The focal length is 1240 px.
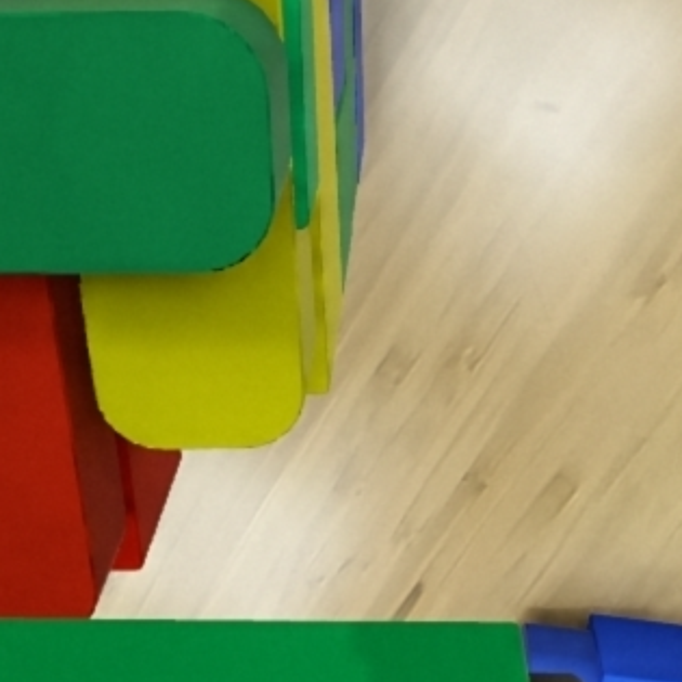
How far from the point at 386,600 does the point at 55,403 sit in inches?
9.15

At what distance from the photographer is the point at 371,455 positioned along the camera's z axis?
362mm

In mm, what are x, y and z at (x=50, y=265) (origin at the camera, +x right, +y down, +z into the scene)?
(-32, -8, 139)

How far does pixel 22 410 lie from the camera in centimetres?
16.8

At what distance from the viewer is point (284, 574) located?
380mm

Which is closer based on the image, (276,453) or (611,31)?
(611,31)

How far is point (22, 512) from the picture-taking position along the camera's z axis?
0.570ft

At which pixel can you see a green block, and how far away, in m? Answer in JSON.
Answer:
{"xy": [163, 126], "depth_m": 0.132}

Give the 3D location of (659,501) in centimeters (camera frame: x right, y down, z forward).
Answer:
(9.5, 4.8, 36.3)

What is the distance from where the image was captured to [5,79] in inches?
5.17

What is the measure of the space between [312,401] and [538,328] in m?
0.067

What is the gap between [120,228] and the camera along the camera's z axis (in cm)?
13.7

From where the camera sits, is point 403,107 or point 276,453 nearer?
point 403,107

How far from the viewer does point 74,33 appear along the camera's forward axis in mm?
129

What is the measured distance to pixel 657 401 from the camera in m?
0.350

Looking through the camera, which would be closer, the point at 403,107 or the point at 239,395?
the point at 239,395

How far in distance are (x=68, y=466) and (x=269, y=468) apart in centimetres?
19.6

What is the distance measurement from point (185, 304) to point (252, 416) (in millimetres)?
18
